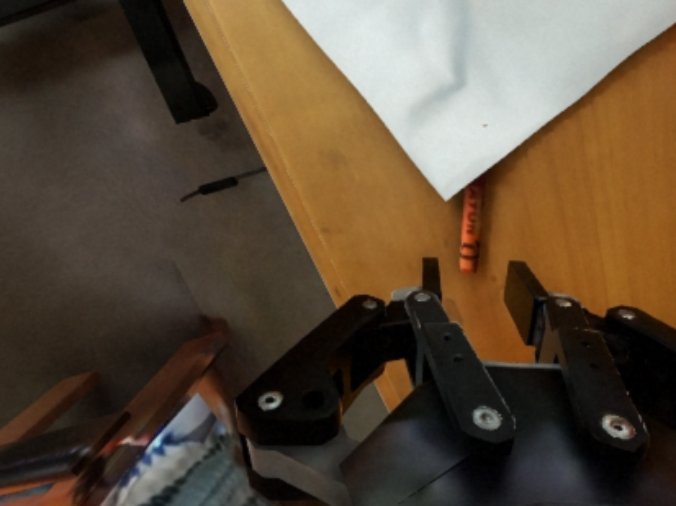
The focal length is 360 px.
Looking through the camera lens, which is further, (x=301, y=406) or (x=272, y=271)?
(x=272, y=271)

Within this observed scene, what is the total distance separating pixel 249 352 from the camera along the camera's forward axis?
1224 millimetres

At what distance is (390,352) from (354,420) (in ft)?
4.17

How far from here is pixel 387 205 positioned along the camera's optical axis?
0.605 feet

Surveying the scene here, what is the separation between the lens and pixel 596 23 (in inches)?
5.07

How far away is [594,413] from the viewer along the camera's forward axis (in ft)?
0.22

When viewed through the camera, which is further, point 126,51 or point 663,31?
point 126,51

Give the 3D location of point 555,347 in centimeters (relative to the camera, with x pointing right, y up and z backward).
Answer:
(6.3, -2.7, -9.3)

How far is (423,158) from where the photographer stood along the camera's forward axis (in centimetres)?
15.5

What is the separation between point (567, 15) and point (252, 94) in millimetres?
138

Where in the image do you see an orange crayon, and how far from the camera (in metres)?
(472, 253), 0.176 metres

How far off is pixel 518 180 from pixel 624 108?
54 millimetres

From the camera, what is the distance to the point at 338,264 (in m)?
0.20

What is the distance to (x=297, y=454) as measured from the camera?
0.08m

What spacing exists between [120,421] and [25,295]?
639 mm

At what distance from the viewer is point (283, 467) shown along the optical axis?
3.24 inches

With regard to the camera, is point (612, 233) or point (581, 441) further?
point (612, 233)

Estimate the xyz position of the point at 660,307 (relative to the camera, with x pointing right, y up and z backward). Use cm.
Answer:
(18.2, -3.1, -17.3)
